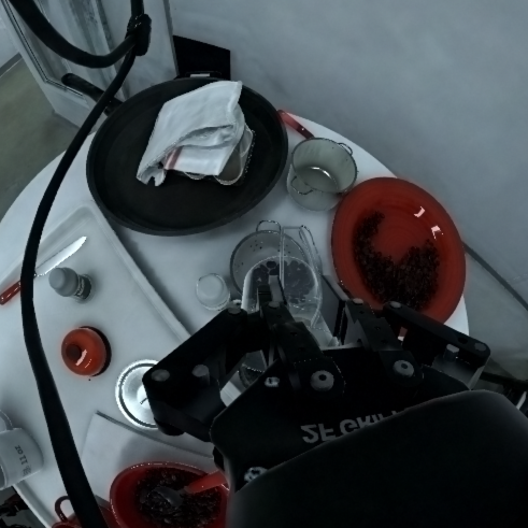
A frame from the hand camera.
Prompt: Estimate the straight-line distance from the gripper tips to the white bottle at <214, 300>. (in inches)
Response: Estimated at 5.5 inches.

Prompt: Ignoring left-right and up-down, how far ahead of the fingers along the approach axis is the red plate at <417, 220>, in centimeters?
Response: Roughly 24.1 centimeters ahead of the tips.

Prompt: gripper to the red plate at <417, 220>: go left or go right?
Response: right

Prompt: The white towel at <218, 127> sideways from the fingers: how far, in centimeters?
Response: Something like 6.7 centimeters left.

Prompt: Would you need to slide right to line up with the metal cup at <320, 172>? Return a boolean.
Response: True

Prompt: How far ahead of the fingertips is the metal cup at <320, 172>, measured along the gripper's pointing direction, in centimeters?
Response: 28.6 centimeters forward.

